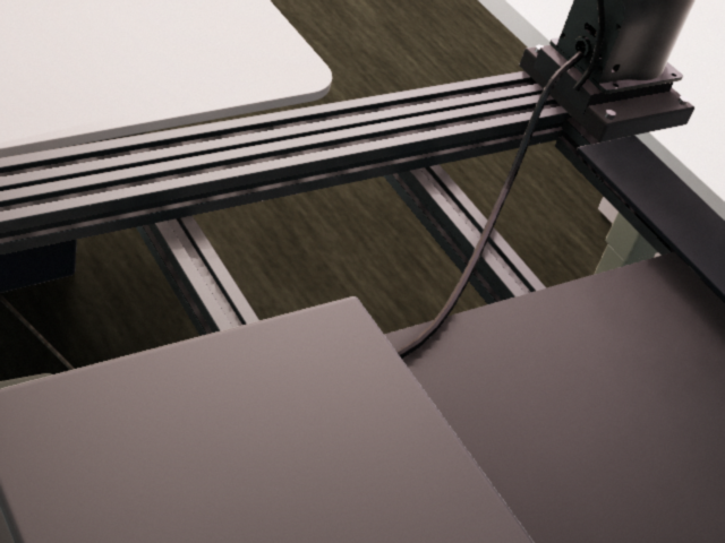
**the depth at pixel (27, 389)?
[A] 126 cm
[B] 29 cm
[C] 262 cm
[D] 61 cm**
D

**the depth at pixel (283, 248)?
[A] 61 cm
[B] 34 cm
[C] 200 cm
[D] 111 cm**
C

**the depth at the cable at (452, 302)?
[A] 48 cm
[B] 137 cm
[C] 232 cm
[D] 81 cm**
D

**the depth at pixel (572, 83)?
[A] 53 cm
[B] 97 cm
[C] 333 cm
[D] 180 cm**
B

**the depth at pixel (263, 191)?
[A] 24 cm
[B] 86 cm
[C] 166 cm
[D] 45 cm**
B

